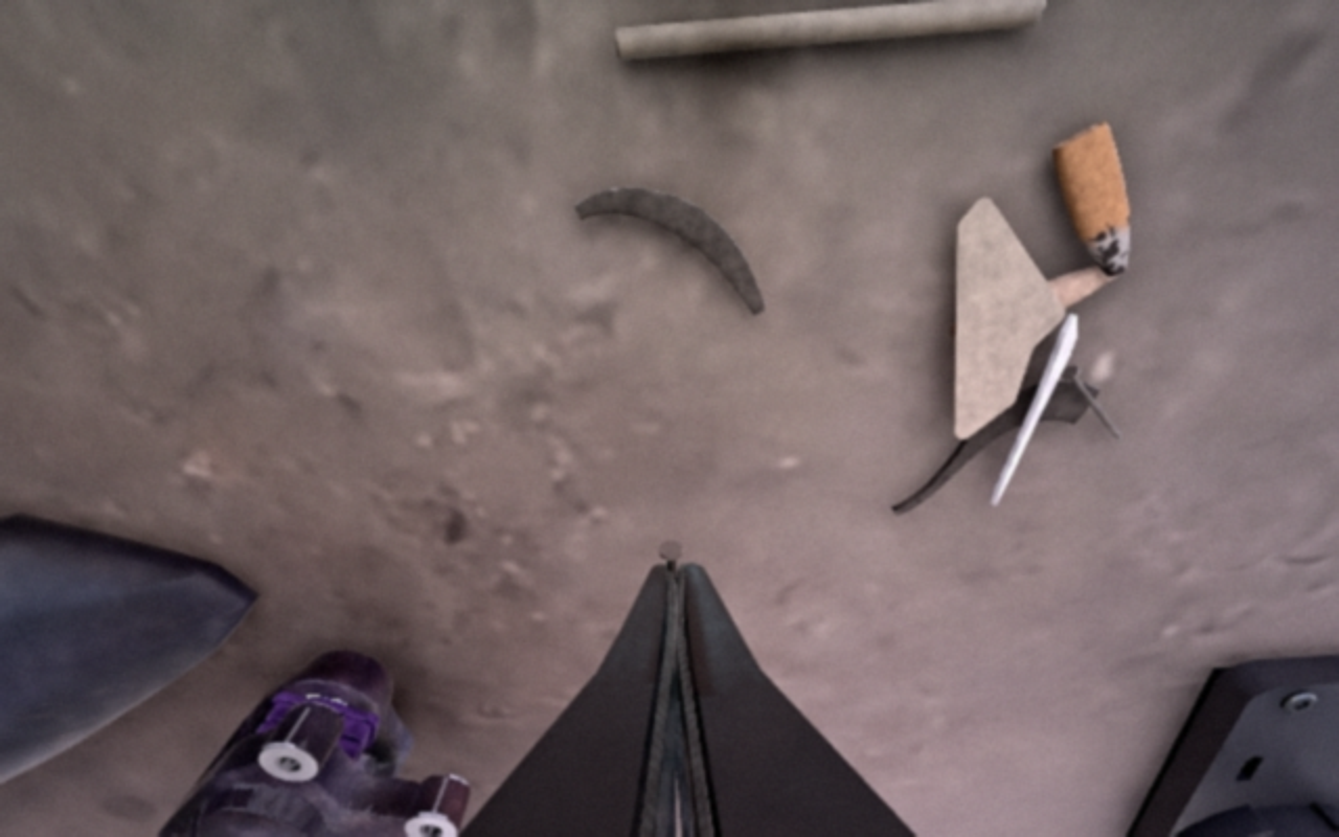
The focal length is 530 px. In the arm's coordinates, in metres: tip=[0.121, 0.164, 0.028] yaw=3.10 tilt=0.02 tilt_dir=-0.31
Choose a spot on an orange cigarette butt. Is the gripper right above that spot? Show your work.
Orange cigarette butt: at (1095, 176)
Going straight down, the gripper lands at: (673, 442)
Offset right in the image: about 0.092 m
Offset up in the image: about 0.064 m
Image right, in the arm's axes = (cos(yaw), sin(yaw)) = (cos(3.10), sin(3.10)) = (-0.999, 0.042)
Image up, in the arm's axes = (-sin(yaw), cos(yaw)) = (-0.042, -0.999)
Move = offset right * image right + offset up * image up = 0.092 * (-0.999, 0.042) + 0.064 * (-0.042, -0.999) = (-0.095, -0.060) m
New position = tip + move = (0.121, 0.164) + (-0.095, -0.060) = (0.026, 0.104) m
Length of the move = sqrt((-0.095)^2 + (-0.060)^2) = 0.112 m
Lined up (within 0.02 m)? 0.112 >= 0.02, so no
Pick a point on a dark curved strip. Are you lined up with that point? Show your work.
Dark curved strip: at (641, 204)
Going straight down, the gripper lands at: (673, 442)
Offset right in the image: about -0.004 m
Offset up in the image: about 0.063 m
Image right, in the arm's axes = (cos(yaw), sin(yaw)) = (cos(3.10), sin(3.10)) = (-0.999, 0.042)
Image up, in the arm's axes = (-sin(yaw), cos(yaw)) = (-0.042, -0.999)
Move = offset right * image right + offset up * image up = -0.004 * (-0.999, 0.042) + 0.063 * (-0.042, -0.999) = (0.001, -0.063) m
New position = tip + move = (0.121, 0.164) + (0.001, -0.063) = (0.122, 0.101) m
Length of the move = sqrt(0.001^2 + (-0.063)^2) = 0.063 m
Lined up (within 0.02 m)? 0.063 >= 0.02, so no
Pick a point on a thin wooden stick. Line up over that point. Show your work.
Thin wooden stick: at (944, 15)
Going straight down, the gripper lands at: (673, 442)
Offset right in the image: about 0.056 m
Offset up in the image: about 0.093 m
Image right, in the arm's axes = (cos(yaw), sin(yaw)) = (cos(3.10), sin(3.10)) = (-0.999, 0.042)
Image up, in the arm's axes = (-sin(yaw), cos(yaw)) = (-0.042, -0.999)
Move = offset right * image right + offset up * image up = 0.056 * (-0.999, 0.042) + 0.093 * (-0.042, -0.999) = (-0.060, -0.091) m
New position = tip + move = (0.121, 0.164) + (-0.060, -0.091) = (0.061, 0.073) m
Length of the move = sqrt((-0.060)^2 + (-0.091)^2) = 0.109 m
Already lined up (within 0.02 m)? 0.109 >= 0.02, so no
